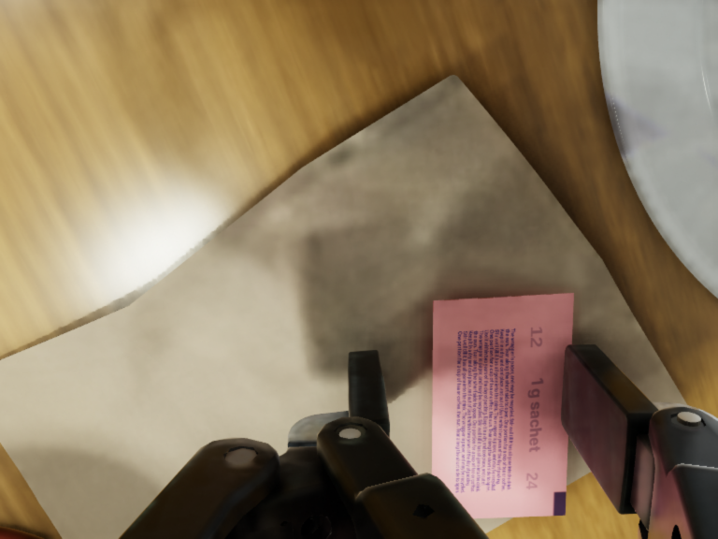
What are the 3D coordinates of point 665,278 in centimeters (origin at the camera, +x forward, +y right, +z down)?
(17.0, 7.4, 0.2)

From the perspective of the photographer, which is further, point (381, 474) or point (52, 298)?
point (52, 298)

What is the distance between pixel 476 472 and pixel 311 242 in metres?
0.074

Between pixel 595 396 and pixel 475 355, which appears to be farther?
pixel 475 355

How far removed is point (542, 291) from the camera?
16.6 cm

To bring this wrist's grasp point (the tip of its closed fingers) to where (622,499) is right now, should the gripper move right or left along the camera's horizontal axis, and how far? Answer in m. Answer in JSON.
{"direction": "right", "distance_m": 0.024}

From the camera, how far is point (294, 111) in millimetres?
158

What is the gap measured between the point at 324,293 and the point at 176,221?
3.9 centimetres

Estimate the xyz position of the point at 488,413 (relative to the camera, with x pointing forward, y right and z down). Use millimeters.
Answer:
(172, 32, 35)

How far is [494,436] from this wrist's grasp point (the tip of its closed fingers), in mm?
17

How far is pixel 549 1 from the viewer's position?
0.152 meters

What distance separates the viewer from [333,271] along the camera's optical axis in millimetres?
158

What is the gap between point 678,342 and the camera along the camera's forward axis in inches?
6.86

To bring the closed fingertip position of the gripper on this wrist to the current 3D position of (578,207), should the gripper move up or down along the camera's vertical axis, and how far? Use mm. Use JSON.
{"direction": "up", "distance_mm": 41}

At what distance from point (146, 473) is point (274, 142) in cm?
9.2

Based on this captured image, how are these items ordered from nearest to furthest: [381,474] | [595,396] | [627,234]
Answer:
[381,474] → [595,396] → [627,234]

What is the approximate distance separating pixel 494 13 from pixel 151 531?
122 millimetres

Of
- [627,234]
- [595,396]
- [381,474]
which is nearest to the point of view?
[381,474]

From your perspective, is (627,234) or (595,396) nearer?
(595,396)

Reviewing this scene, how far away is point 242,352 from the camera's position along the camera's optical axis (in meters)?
0.170

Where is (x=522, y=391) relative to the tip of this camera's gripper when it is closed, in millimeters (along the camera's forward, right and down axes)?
(1, 13, 3)

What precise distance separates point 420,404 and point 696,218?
7.9 cm

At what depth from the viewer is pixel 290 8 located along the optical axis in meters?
0.152

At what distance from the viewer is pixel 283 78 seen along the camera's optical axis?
156 mm

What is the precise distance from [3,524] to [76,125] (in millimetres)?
109

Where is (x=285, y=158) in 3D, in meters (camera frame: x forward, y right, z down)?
(0.161, -0.017, -0.025)

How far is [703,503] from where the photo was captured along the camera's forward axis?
0.092m
